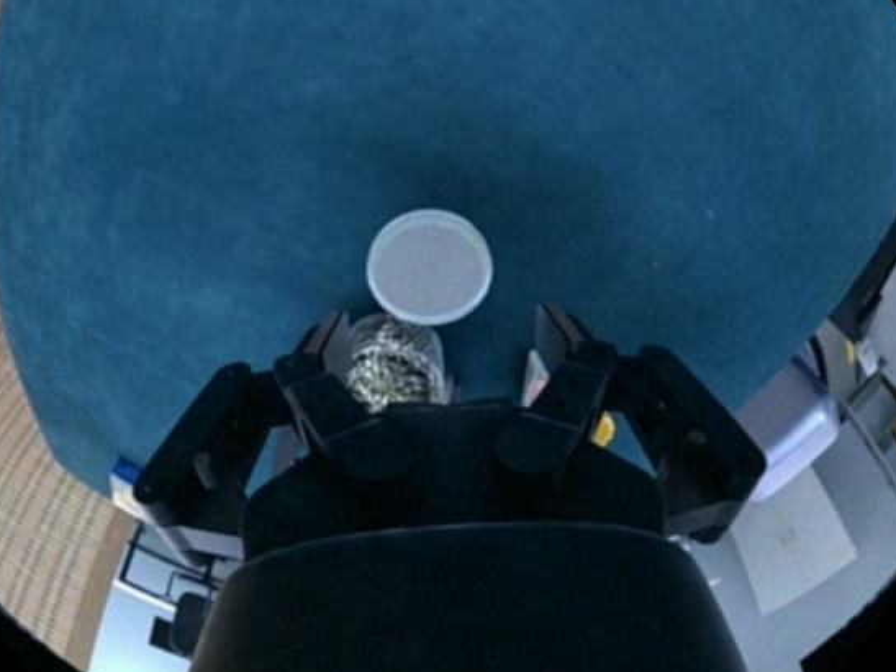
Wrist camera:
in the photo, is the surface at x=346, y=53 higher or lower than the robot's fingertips higher
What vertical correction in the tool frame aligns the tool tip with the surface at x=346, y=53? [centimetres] up 11.5
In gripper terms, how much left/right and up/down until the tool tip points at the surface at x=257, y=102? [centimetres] left 8.2, up 9.8
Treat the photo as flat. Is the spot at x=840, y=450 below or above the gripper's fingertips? below
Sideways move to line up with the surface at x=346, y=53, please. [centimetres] left 4.0
